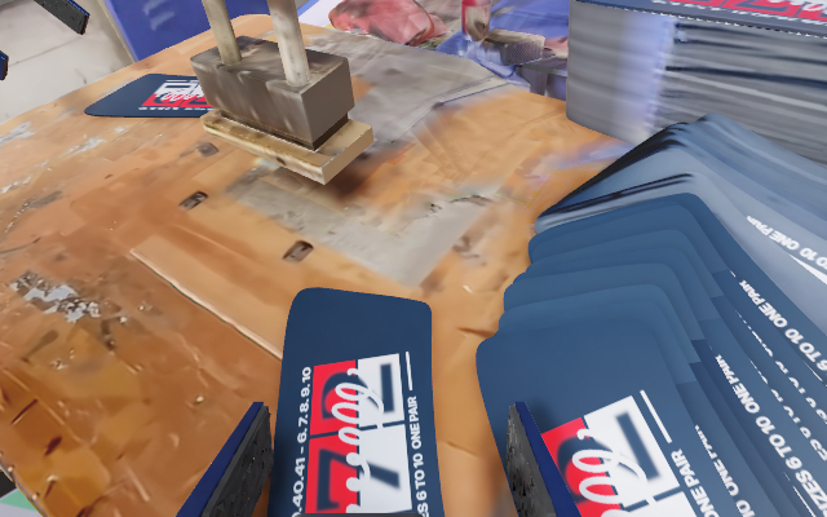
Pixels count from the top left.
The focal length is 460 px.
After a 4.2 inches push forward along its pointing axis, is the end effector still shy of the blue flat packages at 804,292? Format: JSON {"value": false}
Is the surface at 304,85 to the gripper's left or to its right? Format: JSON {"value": "left"}
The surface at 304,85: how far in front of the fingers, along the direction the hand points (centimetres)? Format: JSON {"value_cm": 12.0}
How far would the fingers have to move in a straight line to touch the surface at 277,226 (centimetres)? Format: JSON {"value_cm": 19.9}
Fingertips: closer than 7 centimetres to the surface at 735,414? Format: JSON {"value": false}
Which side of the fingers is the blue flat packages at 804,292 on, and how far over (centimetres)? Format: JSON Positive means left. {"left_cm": -19.6}
